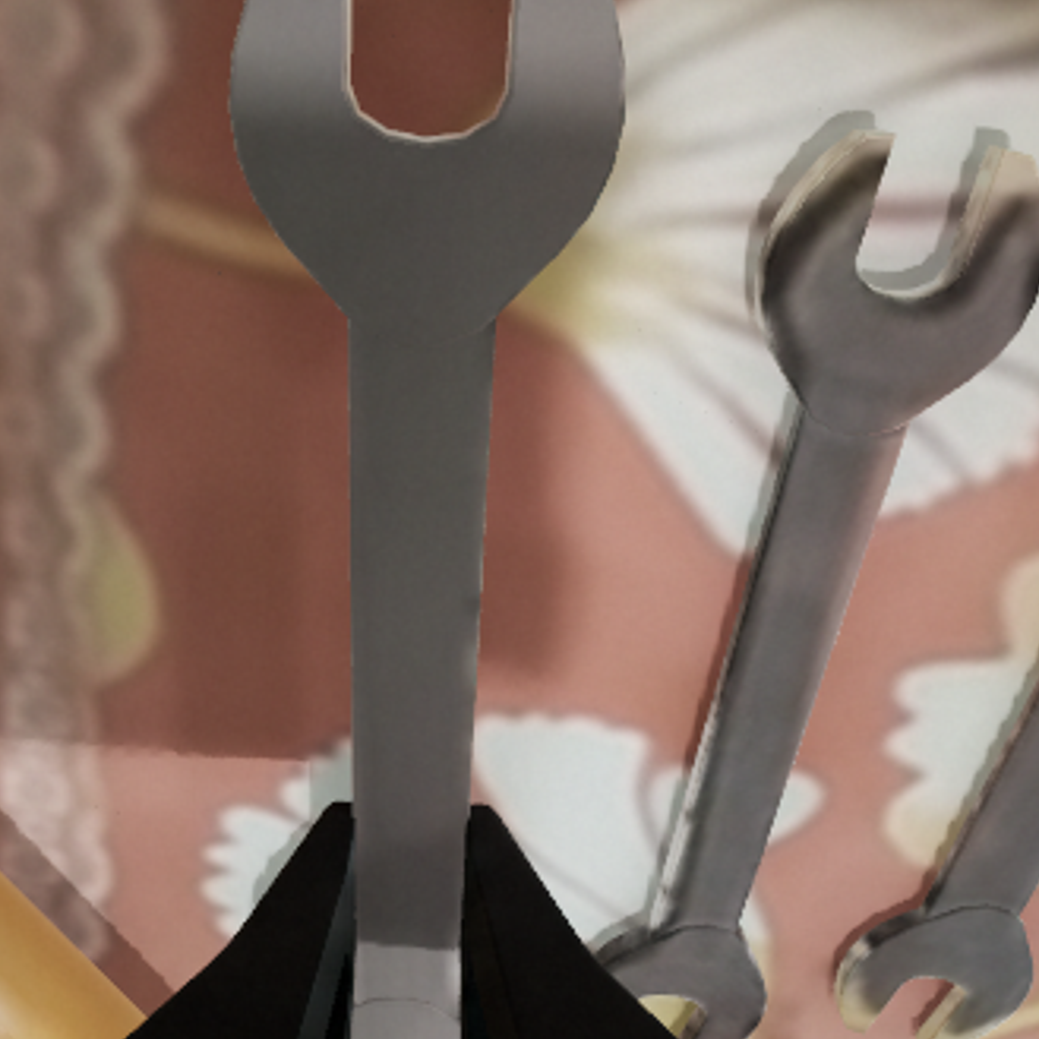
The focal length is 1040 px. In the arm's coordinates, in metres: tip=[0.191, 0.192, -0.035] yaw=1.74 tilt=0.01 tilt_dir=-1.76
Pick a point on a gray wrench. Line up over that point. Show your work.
Gray wrench: at (945, 326)
Spot straight below the gripper: (412, 758)
Offset right in the image ≈ 0.049 m
Offset up in the image ≈ 0.058 m
Image right, in the arm's axes = (cos(yaw), sin(yaw)) = (cos(1.74), sin(1.74)) = (-0.168, 0.986)
Image up, in the arm's axes = (-sin(yaw), cos(yaw)) = (-0.986, -0.168)
Move = offset right × image right + offset up × image up = 0.049 × (-0.168, 0.986) + 0.058 × (-0.986, -0.168) = (-0.065, 0.039) m
New position = tip + move = (0.191, 0.192) + (-0.065, 0.039) = (0.126, 0.231) m
Length of the move = √((-0.065)² + 0.039²) = 0.076 m
Lined up to begin with (within 0.02 m)? 0.076 ≥ 0.02, so no
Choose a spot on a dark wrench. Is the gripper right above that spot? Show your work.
Dark wrench: at (974, 901)
Spot straight below the gripper: (412, 758)
Offset right in the image ≈ 0.073 m
Offset up in the image ≈ -0.018 m
Image right, in the arm's axes = (cos(yaw), sin(yaw)) = (cos(1.74), sin(1.74)) = (-0.168, 0.986)
Image up, in the arm's axes = (-sin(yaw), cos(yaw)) = (-0.986, -0.168)
Move = offset right × image right + offset up × image up = 0.073 × (-0.168, 0.986) + (-0.018) × (-0.986, -0.168) = (0.005, 0.075) m
New position = tip + move = (0.191, 0.192) + (0.005, 0.075) = (0.196, 0.267) m
Length of the move = √(0.005² + 0.075²) = 0.075 m
Lined up (within 0.02 m)? 0.075 ≥ 0.02, so no
